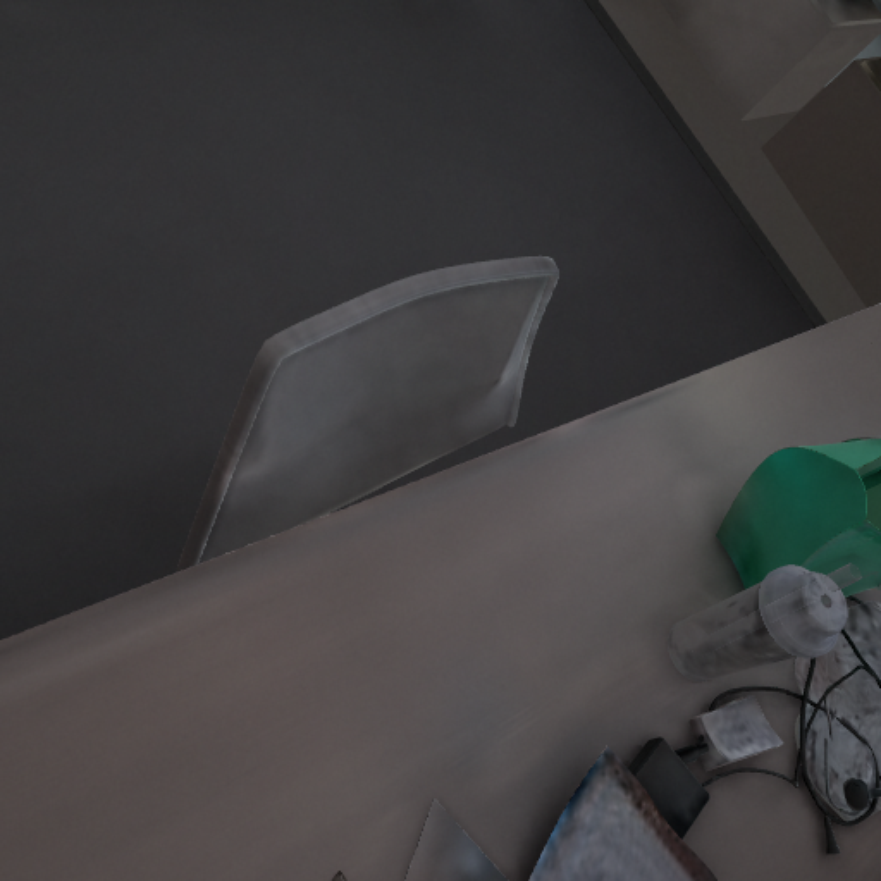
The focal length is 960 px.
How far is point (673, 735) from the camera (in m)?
1.063
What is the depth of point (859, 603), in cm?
126.5
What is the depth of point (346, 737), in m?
0.900
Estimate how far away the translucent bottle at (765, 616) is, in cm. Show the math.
Real span ≈ 8.2 cm
Opposite edges: (758, 583), (775, 662)
Apparent span = √((775 - 758)² + (662 - 583)²) = 81 px
Depth = focal length · real span / apparent span = 960 · 8.2 / 81 = 97.2 cm
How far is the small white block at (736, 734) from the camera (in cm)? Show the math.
Real span ≈ 6.1 cm
Opposite edges: (726, 703), (744, 758)
Apparent span = √((744 - 726)² + (758 - 703)²) = 58 px
Depth = focal length · real span / apparent span = 960 · 6.1 / 58 = 101.0 cm
